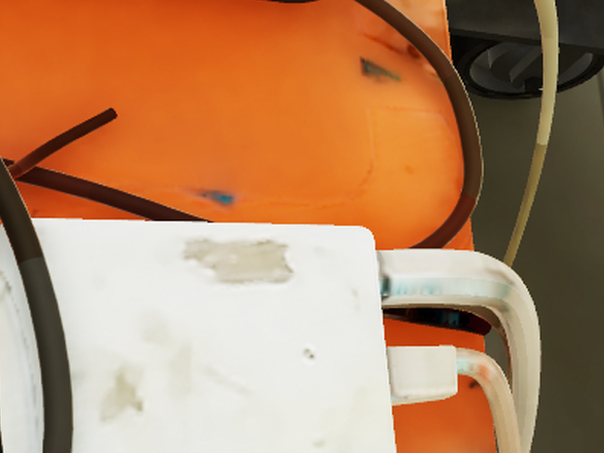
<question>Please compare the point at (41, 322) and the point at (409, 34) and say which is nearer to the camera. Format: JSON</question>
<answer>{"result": "point at (41, 322)"}</answer>
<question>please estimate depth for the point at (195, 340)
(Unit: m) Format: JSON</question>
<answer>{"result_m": 0.246}</answer>
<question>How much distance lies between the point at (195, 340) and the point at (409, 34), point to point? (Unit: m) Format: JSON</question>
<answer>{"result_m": 0.130}</answer>
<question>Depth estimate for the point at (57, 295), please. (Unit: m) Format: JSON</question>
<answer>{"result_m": 0.239}</answer>
